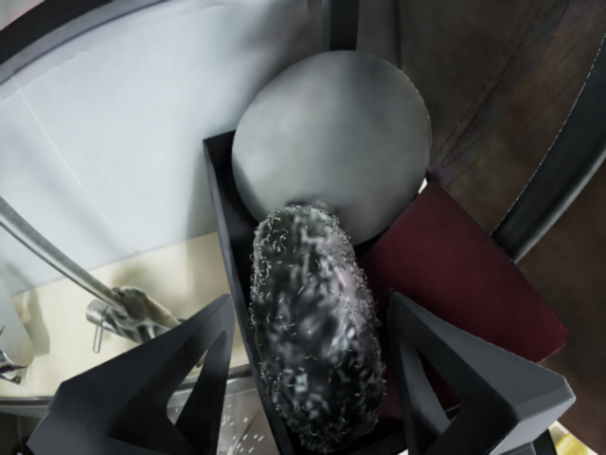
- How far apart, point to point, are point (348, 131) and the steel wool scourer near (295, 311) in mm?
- Roughly 95 mm.
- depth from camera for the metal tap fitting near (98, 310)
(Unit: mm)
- Roughly 162 mm.
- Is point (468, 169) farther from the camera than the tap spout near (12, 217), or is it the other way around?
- Point (468, 169).
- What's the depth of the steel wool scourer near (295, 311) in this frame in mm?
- Roughly 96 mm.
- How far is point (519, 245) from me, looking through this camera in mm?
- Roughly 83 mm.
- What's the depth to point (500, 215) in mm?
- Roughly 152 mm.
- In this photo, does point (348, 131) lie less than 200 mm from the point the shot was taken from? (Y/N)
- Y.
